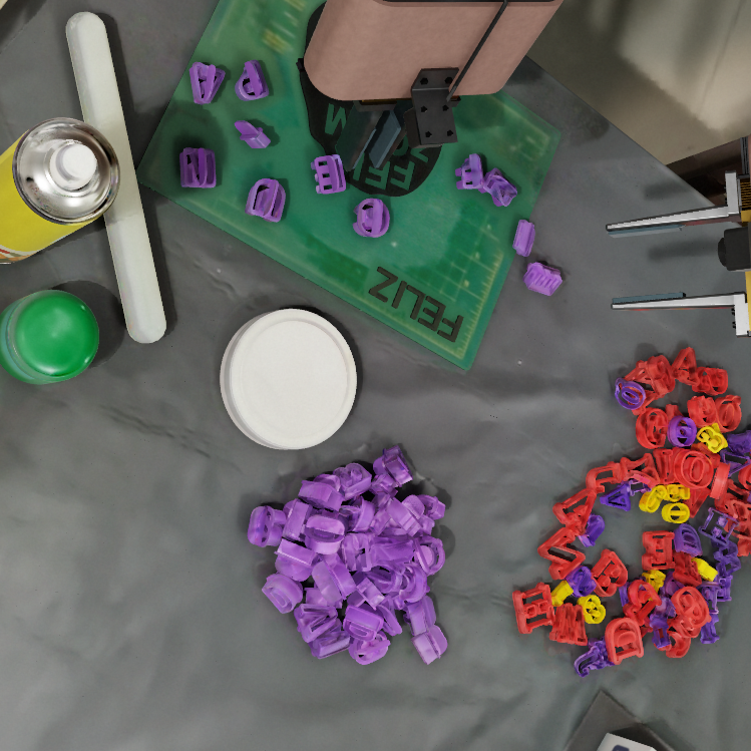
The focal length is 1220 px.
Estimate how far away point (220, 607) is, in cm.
85.6
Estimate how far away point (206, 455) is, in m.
0.857
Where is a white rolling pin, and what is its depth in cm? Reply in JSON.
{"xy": [97, 75], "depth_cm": 80.6}
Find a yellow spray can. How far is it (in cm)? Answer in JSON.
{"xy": [21, 185], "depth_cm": 64.1}
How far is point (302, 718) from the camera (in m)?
0.882
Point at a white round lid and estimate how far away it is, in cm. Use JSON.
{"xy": [266, 377], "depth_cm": 86.2}
